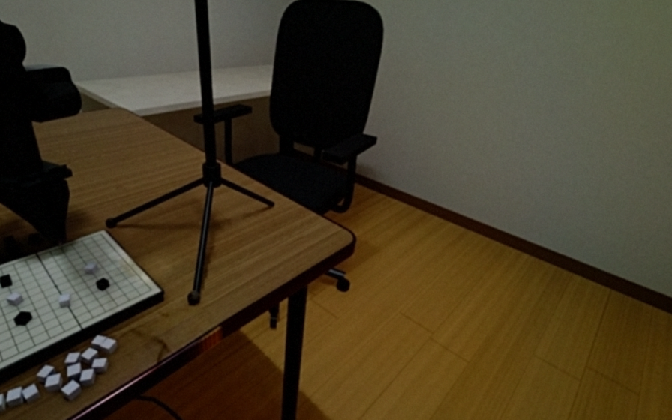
In camera coordinates, pixel 259,398 has a depth of 4 feet.
A straight line from pixel 259,398 to pixel 520,138 would be 5 feet long.
Along the camera's viewing axis, pixel 457,346 is 5 feet out.
From the viewpoint of this photo, pixel 409,370 is 4 feet away.
Of the pair pixel 520,138 and pixel 139,256, the one farther out is pixel 520,138.
Looking through the camera, pixel 570,97 is about 6 feet away.
Seen from the camera, pixel 482,325 lies at a depth of 5 feet.
